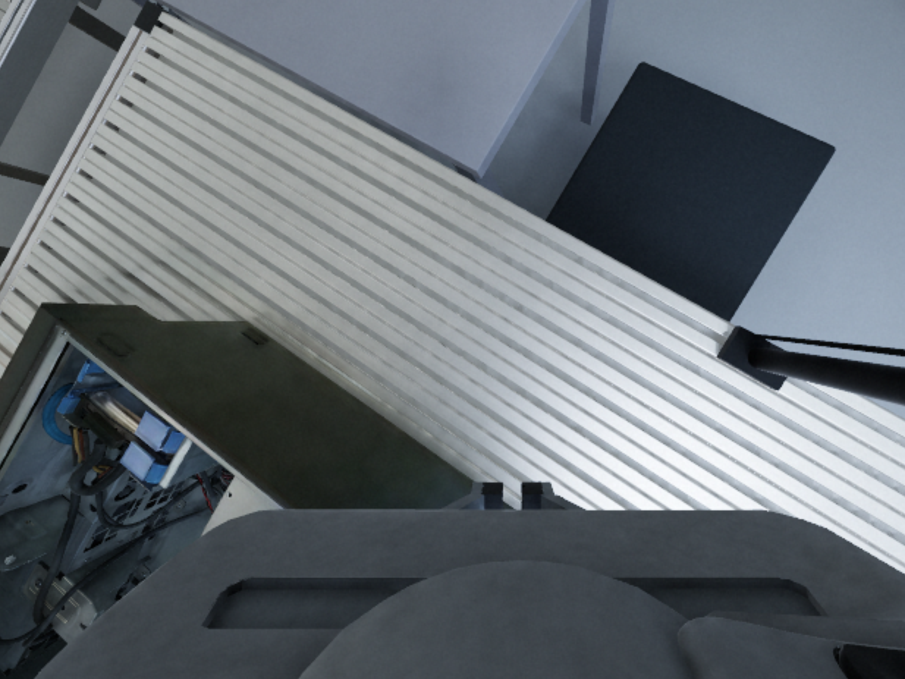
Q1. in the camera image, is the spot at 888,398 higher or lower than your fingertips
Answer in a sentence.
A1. In the camera image, the spot at 888,398 appears higher than the fingertips.

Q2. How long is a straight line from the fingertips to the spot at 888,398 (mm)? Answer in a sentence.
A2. The spot at 888,398 is located 221 millimetres from the end effector's fingertips.

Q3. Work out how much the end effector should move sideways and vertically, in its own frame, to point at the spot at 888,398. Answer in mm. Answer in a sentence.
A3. The in-plane displacement from the gripper axis to the spot at 888,398 amounts to 216 millimetres right and 44 millimetres up.

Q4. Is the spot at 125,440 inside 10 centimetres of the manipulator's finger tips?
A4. no

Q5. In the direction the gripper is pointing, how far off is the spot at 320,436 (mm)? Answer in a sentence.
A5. Along the tool axis, the spot at 320,436 sits beyond the tool tip by 151 millimetres.

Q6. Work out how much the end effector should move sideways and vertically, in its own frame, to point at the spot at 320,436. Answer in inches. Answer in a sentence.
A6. To line the gripper up with the spot at 320,436 in its own frame, it should move 6.8 inches left and 0.5 inches down.

